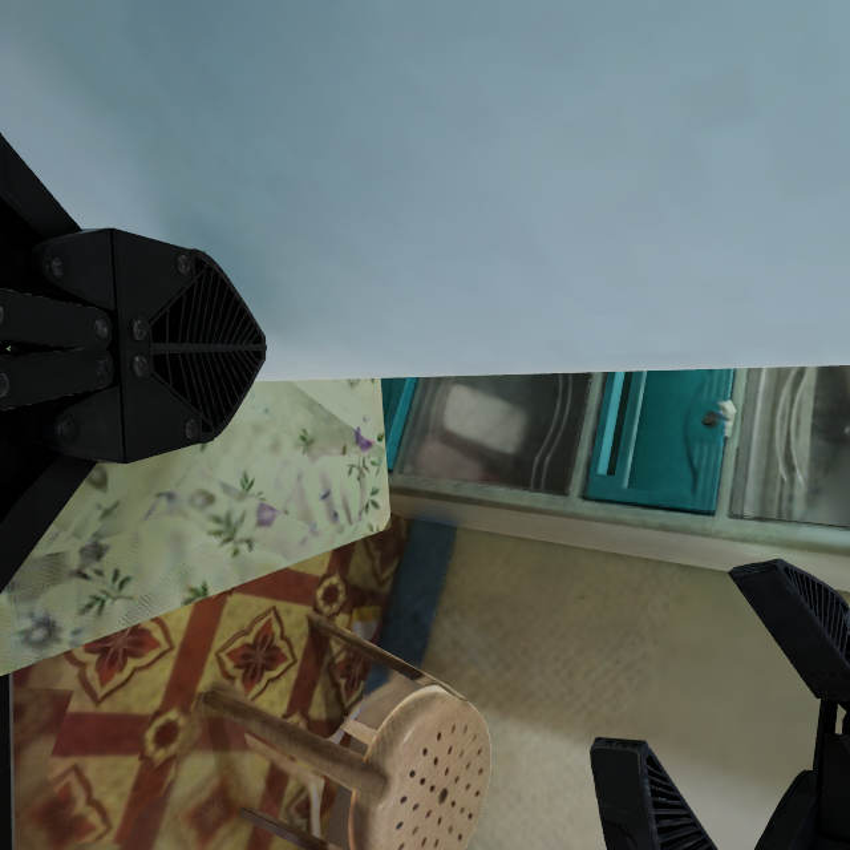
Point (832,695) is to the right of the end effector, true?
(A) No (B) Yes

B

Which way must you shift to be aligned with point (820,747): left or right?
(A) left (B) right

B

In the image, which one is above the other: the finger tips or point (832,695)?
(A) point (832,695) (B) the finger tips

B

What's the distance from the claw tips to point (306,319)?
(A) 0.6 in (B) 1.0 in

B

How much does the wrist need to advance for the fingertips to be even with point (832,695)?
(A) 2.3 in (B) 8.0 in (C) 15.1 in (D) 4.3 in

D

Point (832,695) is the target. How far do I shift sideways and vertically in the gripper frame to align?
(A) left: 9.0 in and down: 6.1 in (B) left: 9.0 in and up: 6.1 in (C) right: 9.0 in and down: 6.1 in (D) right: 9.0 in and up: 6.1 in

C

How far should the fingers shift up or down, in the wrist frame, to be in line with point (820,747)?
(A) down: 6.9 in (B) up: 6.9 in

A

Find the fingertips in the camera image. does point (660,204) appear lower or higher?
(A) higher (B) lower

A

